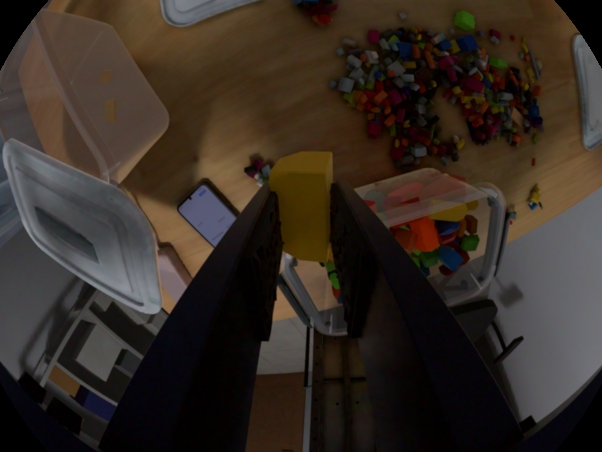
i need the depth for the yellow brick at (309, 184)
Answer:
Looking through the camera, the yellow brick at (309, 184) is about 2.9 in away.
I'd like the distance from the camera to the spot at (203, 14).
Answer:
The camera is separated from the spot at (203, 14) by 7.4 in.
Can you tell how far the box lid at (132, 268) is from the camera?
Answer:
The estimated depth of the box lid at (132, 268) from the camera is 7.9 in.
Which is closest to the camera between the spot at (525, 298) and the spot at (203, 250)?
Answer:
Of the spot at (203, 250) and the spot at (525, 298), the one nearer the lens is the spot at (203, 250).
In terms of depth, which comes first from the camera: the spot at (160, 78) or the spot at (156, 179)?
Answer:
Checking the spot at (160, 78) against the spot at (156, 179), the one with less depth is the spot at (160, 78).
Check which of the spot at (128, 252) and the spot at (546, 165) is farther from the camera.
Answer:
For the spot at (128, 252) versus the spot at (546, 165), the deeper object is the spot at (546, 165).
